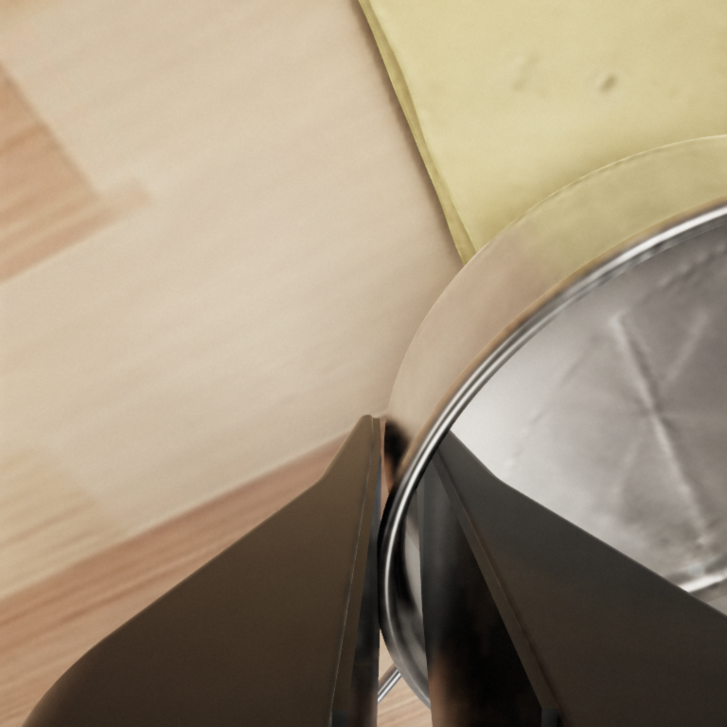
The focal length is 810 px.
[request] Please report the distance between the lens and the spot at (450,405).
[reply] Approx. 8cm
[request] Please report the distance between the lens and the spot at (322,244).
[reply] Approx. 14cm
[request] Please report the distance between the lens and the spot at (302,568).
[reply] Approx. 7cm
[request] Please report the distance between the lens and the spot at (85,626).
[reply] Approx. 18cm
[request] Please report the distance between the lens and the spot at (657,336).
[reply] Approx. 12cm
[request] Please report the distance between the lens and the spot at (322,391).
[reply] Approx. 16cm
